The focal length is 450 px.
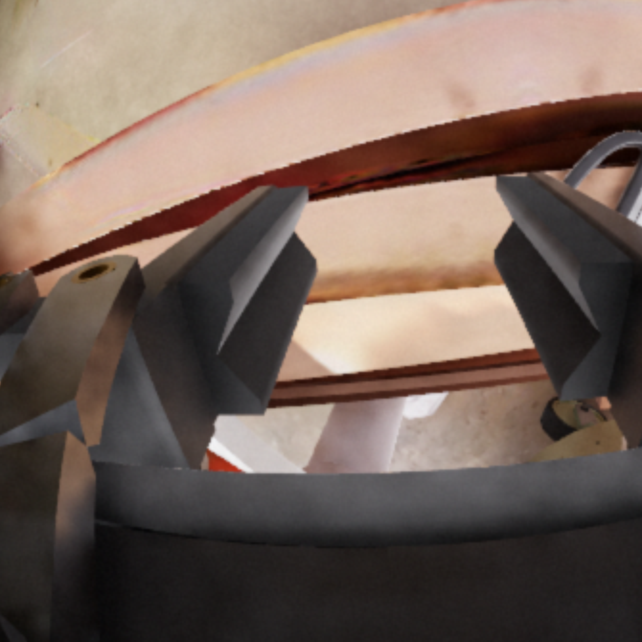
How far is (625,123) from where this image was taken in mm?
230

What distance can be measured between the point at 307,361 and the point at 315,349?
14 millimetres

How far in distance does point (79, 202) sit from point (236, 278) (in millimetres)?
313

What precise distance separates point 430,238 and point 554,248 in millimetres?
170

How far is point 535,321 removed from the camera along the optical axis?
7.1 cm

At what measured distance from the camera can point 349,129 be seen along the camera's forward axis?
0.229m

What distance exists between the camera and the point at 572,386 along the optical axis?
56mm

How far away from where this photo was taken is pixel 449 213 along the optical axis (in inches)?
8.47

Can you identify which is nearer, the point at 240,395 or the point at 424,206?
the point at 240,395

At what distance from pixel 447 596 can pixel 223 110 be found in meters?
0.276

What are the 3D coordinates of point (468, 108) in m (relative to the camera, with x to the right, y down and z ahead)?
(0.071, -0.109, 0.205)

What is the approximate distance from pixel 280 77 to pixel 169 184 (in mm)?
99

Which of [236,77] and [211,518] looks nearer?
[211,518]

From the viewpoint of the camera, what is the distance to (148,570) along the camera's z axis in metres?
0.020

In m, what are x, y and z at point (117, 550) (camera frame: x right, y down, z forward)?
(-0.012, 0.012, 0.022)

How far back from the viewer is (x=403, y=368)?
0.386 metres

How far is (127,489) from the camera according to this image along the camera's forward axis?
0.026 meters

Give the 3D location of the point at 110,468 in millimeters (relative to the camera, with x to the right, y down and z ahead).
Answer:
(-15, 10, 28)

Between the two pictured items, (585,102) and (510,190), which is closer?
(510,190)

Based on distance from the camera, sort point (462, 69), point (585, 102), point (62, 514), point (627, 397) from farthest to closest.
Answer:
point (585, 102), point (462, 69), point (627, 397), point (62, 514)

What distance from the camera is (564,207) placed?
68 mm

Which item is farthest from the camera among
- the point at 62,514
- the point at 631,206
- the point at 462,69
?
the point at 462,69

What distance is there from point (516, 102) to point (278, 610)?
9.35 inches
